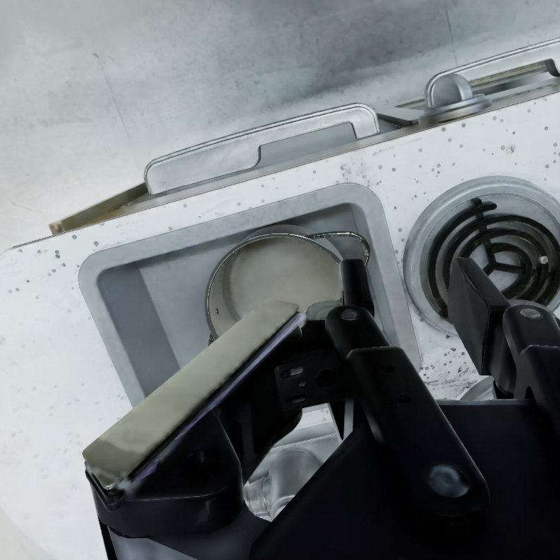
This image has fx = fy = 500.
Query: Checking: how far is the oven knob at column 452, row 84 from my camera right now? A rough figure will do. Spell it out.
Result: thirty-eight centimetres
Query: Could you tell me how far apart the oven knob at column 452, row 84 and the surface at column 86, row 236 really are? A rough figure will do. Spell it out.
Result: thirty-two centimetres
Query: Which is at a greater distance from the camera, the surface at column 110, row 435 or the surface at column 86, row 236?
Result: the surface at column 86, row 236
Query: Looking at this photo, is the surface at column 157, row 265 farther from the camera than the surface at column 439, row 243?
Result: yes
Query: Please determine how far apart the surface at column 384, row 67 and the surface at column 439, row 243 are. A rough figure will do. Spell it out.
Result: sixty-one centimetres
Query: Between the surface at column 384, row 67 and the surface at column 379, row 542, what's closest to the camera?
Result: the surface at column 379, row 542
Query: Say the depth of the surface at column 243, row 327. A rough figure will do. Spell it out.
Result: eleven centimetres
